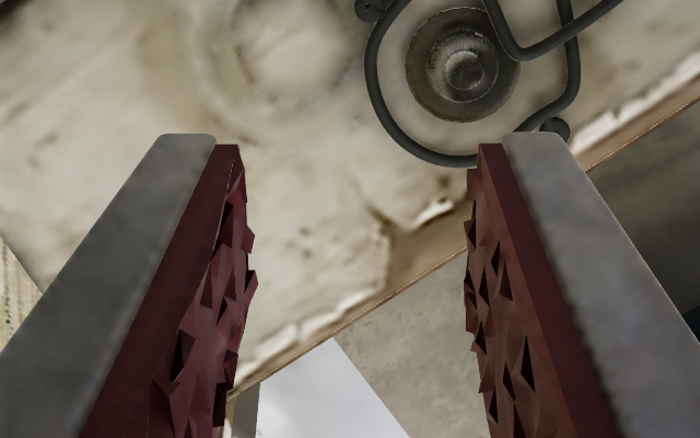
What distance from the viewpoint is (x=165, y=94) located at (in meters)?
0.161

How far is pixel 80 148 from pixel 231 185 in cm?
11.0

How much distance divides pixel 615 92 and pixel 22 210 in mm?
124

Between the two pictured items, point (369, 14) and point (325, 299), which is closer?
point (369, 14)

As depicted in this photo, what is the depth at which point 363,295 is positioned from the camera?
17.0 centimetres

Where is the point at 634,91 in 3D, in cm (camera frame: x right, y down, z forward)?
(5.4, -2.4, 15.3)

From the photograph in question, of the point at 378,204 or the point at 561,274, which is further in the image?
the point at 378,204

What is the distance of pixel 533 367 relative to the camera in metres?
0.046

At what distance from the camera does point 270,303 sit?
173 millimetres

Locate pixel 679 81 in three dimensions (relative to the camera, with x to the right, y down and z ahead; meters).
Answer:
(0.062, -0.026, 0.151)

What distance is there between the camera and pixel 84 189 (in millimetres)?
169

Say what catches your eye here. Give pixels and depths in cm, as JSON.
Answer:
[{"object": "thin rubber ring seal", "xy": [377, 32], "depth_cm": 15.1}]

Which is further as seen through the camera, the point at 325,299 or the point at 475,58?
the point at 325,299

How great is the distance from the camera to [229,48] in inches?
6.19

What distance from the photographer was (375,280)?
0.169 meters

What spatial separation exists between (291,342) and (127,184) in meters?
0.117

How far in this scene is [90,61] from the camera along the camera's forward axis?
0.527 ft
